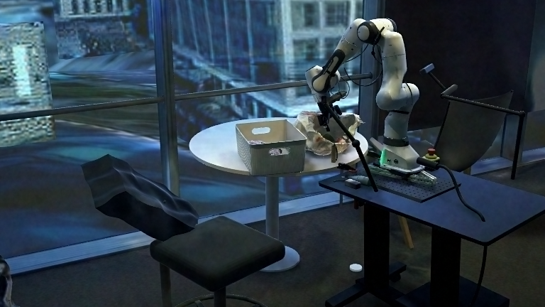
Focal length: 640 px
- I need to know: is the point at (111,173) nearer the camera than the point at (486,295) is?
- yes
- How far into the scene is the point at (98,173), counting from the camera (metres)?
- That's 2.50 meters.
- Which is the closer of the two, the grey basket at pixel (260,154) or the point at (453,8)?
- The grey basket at pixel (260,154) is closest.
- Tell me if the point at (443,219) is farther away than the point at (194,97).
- no
